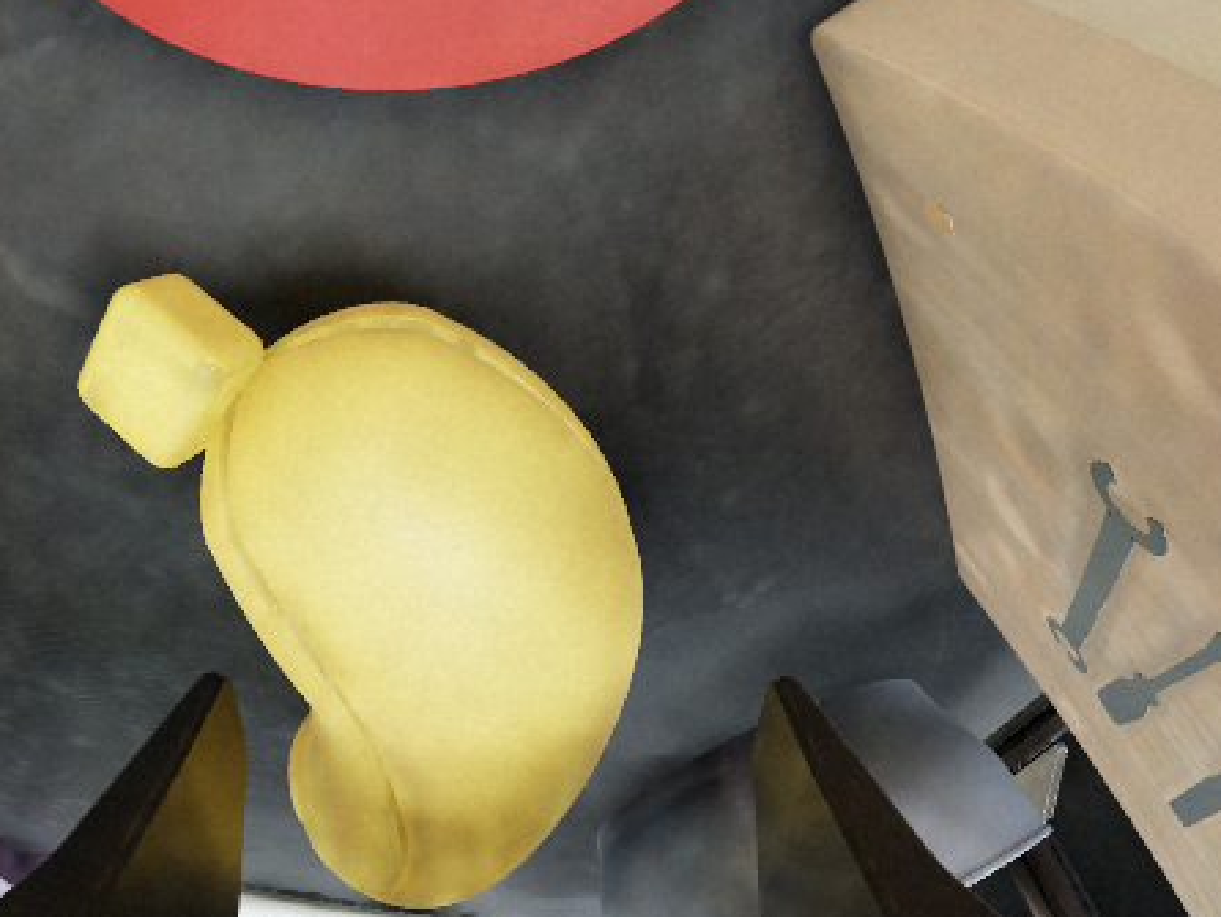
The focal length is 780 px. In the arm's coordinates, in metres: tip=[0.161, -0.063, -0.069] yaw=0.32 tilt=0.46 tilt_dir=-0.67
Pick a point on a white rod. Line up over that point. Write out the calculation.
White rod: at (343, 915)
Where the gripper would land: (453, 569)
Gap right in the picture ≈ -0.039 m
Gap up in the picture ≈ -0.140 m
Picture right, in the arm's axes = (cos(yaw), sin(yaw)) = (cos(0.32), sin(0.32)) = (0.949, 0.315)
Picture up, in the arm's axes = (-sin(yaw), cos(yaw)) = (-0.315, 0.949)
Move = gap right · picture right + gap up · picture up = -0.039 · (0.949, 0.315) + (-0.140) · (-0.315, 0.949) = (0.007, -0.145) m
New position = tip + move = (0.161, -0.063) + (0.007, -0.145) = (0.168, -0.208) m
Distance to move = √(0.007² + (-0.145)²) = 0.145 m
Lined up before moving (within 0.02 m)? 0.145 ≥ 0.02, so no
